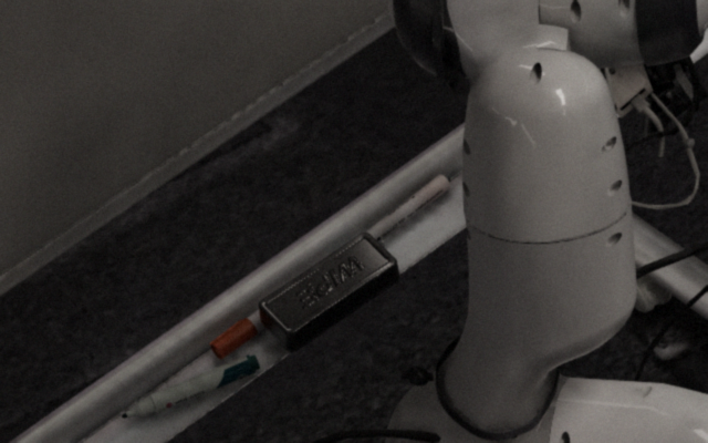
The camera sees the point at (123, 373) at a depth of 248 centimetres.
Measured point to point, the white marker @ (409, 210) and the black whiteboard eraser @ (332, 275) are 12 centimetres apart.
The camera is separated from the point at (326, 351) by 354 centimetres.
Depth-wise, of the point at (18, 364) and the black whiteboard eraser @ (332, 275), the nearer is the black whiteboard eraser @ (332, 275).
